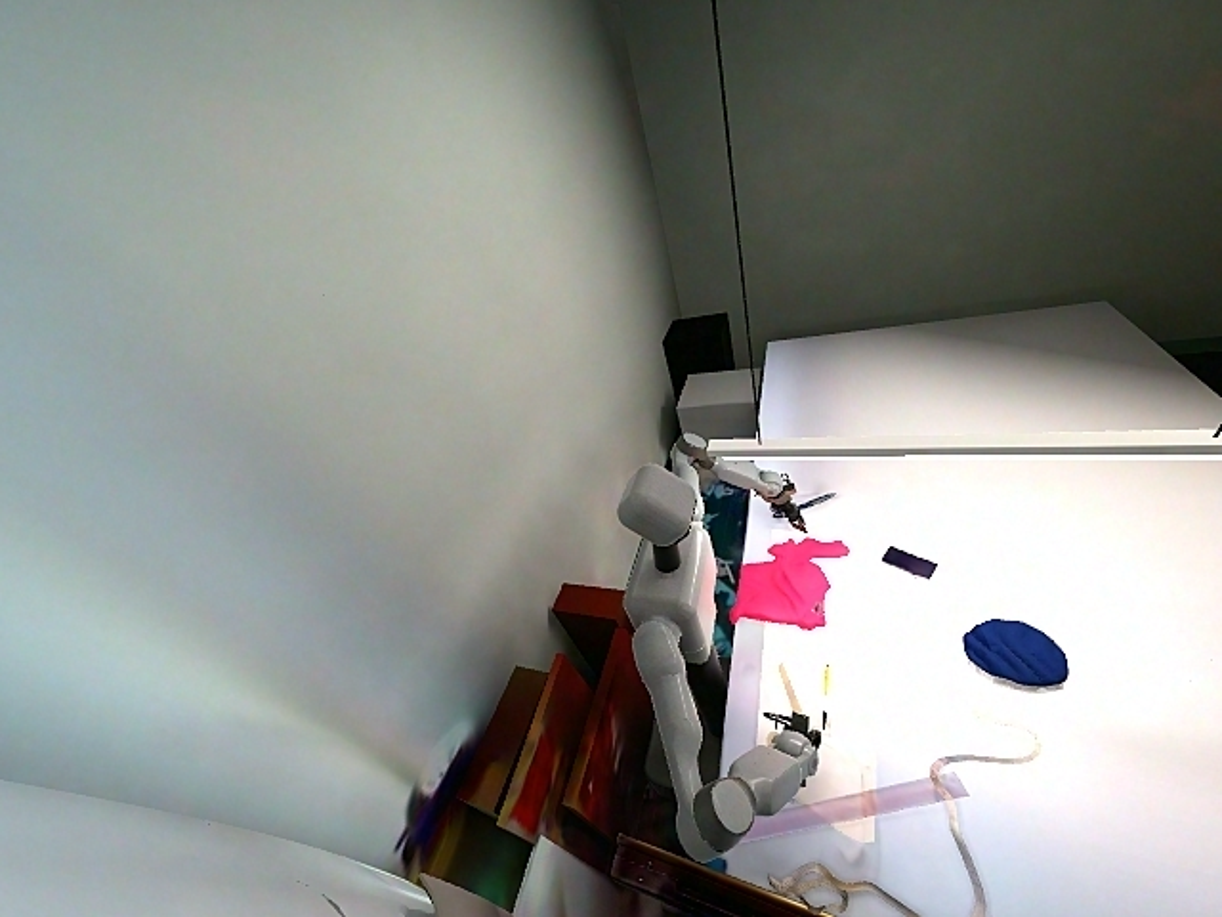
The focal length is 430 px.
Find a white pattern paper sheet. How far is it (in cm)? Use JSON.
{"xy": [848, 700], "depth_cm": 133.6}
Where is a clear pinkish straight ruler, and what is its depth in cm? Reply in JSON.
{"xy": [800, 818], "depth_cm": 116.2}
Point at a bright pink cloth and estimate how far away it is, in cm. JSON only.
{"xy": [768, 597], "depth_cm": 166.3}
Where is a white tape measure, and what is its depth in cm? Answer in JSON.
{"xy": [980, 906], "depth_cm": 96.4}
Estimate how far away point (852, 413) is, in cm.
232.3
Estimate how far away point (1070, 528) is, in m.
1.54
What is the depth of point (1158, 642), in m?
1.23
